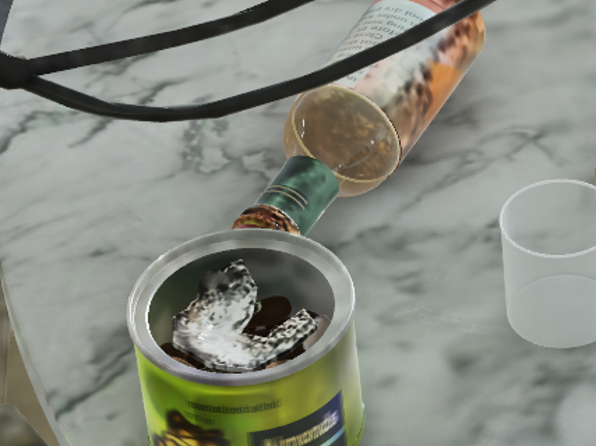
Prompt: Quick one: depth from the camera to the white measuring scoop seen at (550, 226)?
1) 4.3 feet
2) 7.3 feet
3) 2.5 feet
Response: 1

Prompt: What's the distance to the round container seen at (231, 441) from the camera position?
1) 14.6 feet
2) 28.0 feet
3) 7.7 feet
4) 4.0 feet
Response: 4

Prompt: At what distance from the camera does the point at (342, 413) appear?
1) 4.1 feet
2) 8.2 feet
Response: 1

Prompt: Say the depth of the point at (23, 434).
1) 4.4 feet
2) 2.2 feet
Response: 1

